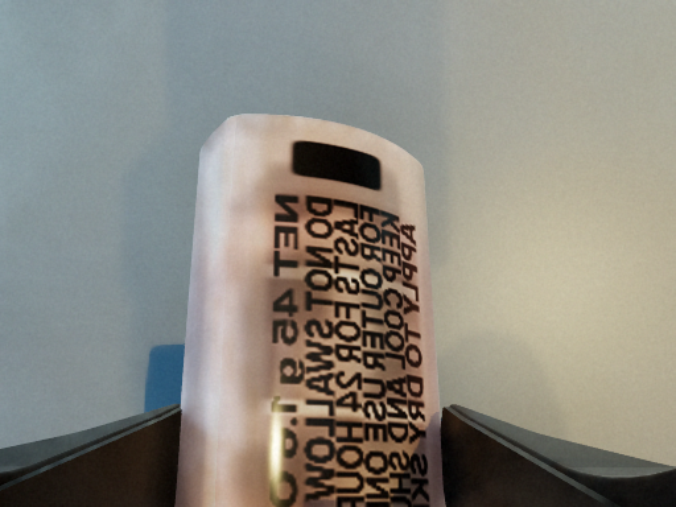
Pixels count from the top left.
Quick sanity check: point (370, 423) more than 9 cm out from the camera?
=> Yep.
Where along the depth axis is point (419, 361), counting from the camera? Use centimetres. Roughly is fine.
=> 13 cm.
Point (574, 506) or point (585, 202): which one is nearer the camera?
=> Point (574, 506).
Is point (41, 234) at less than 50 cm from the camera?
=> Yep.
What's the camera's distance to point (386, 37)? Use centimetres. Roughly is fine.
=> 30 cm.
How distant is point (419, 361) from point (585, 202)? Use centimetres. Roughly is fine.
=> 18 cm.
